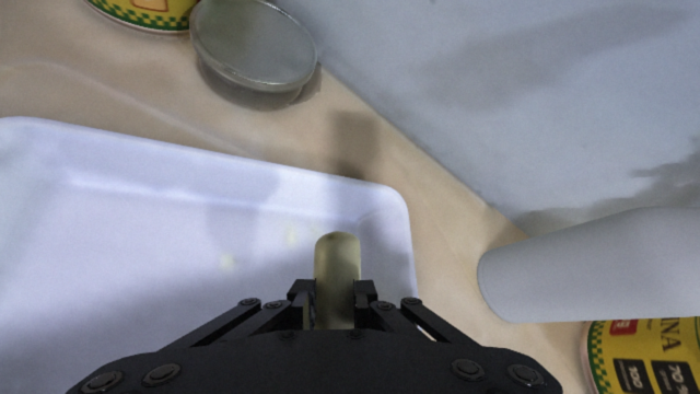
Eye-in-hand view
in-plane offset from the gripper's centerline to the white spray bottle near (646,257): Right by 17.1 centimeters; up by 0.9 centimeters
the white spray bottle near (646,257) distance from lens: 15.2 centimeters
